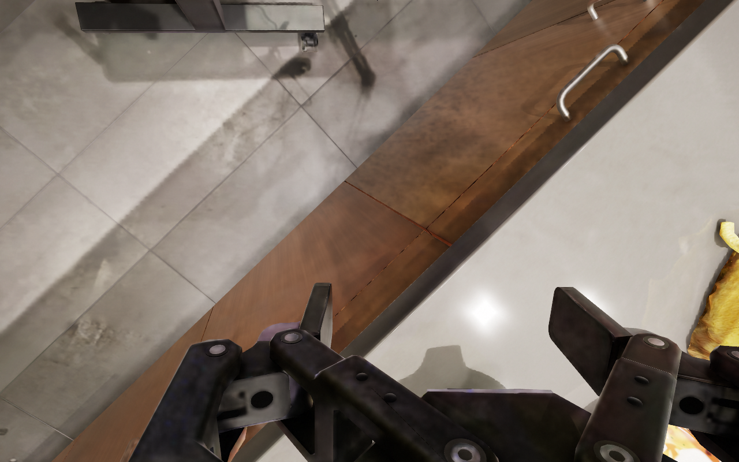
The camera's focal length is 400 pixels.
What's the straight distance from point x=304, y=268 over to point x=48, y=154?
A. 0.818 m
B. 0.519 m
C. 0.210 m
D. 0.330 m
Answer: A.
Point x=304, y=268 or point x=484, y=182: which one is nearer the camera?
A. point x=304, y=268
B. point x=484, y=182
Answer: B.
What's the distance from my viewpoint to point x=521, y=445?
A. 0.079 m
B. 0.354 m
C. 0.750 m
D. 0.167 m
Answer: A.
What's nearer the camera in this picture, point x=457, y=38 or point x=48, y=154?
A. point x=48, y=154
B. point x=457, y=38
Answer: A.
Tell me the distance from the camera to point x=100, y=266.
A. 1.151 m
B. 2.005 m
Answer: A.
